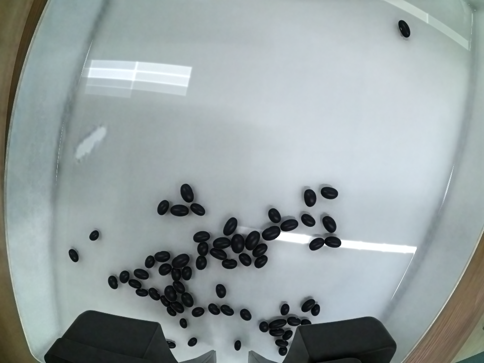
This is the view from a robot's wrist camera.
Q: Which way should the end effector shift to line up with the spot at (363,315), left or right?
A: Right for the spot at (363,315).
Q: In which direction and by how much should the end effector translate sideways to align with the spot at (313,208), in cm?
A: From here, 4.2 centimeters to the right.
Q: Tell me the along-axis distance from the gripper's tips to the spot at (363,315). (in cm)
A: 0.8 centimeters forward.
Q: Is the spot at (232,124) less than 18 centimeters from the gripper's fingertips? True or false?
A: true
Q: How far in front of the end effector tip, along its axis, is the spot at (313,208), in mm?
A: Roughly 9 millimeters ahead of the tips.
